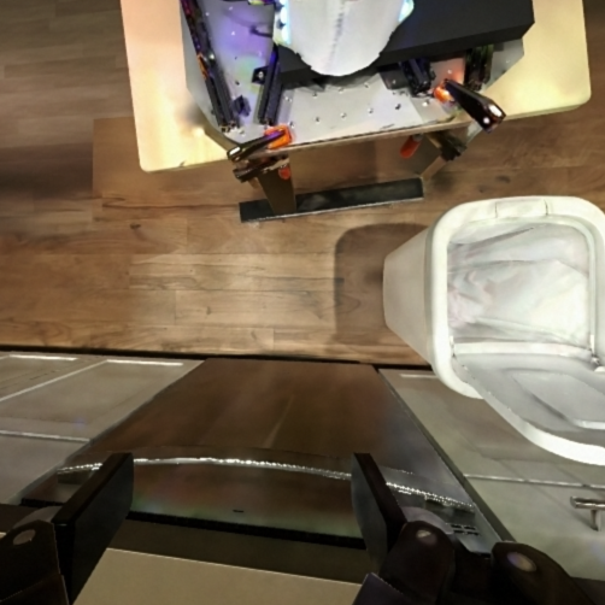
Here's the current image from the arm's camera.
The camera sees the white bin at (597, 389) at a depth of 55.2 centimetres.
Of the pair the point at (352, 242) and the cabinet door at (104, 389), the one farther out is the point at (352, 242).
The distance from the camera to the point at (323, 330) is 121.3 centimetres.
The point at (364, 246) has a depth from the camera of 118.9 centimetres.
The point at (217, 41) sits 44.3 centimetres from the camera.
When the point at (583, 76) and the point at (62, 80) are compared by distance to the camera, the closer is the point at (583, 76).
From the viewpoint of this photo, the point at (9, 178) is 120.2 centimetres away.
